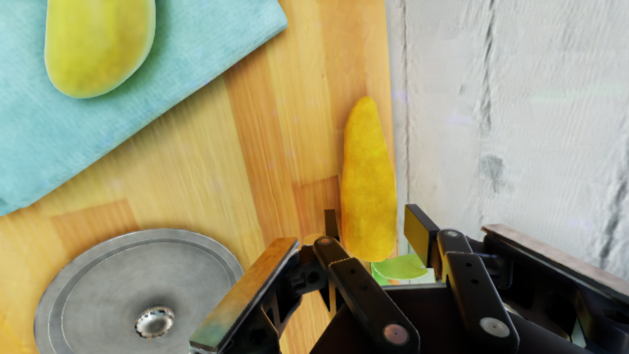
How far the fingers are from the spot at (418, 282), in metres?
Around 0.092 meters, I'd say.
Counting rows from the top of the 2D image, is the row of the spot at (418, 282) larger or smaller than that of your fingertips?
The row number is larger for the spot at (418, 282).
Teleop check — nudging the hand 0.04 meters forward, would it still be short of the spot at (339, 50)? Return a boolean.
false
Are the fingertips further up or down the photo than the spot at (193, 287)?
In the photo, the fingertips appear further up.
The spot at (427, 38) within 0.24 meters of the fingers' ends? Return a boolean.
true
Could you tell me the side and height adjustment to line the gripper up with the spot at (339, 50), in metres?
Approximately 0.020 meters to the left and 0.102 meters up.
